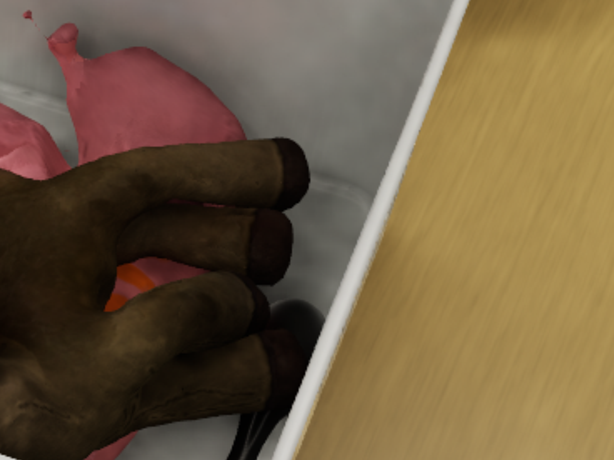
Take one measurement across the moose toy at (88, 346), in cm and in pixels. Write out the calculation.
True size ≈ 9.8 cm
Edge pixels: (64, 172), (103, 446)
Apparent size = √((103 − 64)² + (446 − 172)²) = 277 px
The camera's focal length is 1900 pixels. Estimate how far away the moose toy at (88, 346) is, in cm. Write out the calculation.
Distance from the camera = focal length × true size / apparent size = 1900 × 9.8 / 277 = 67.2 cm
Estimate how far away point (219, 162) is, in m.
0.69
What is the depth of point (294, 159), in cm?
69.7
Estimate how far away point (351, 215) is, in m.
0.76
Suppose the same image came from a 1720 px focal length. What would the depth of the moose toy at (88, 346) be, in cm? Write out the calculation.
Distance from the camera = focal length × true size / apparent size = 1720 × 9.8 / 277 = 60.9 cm
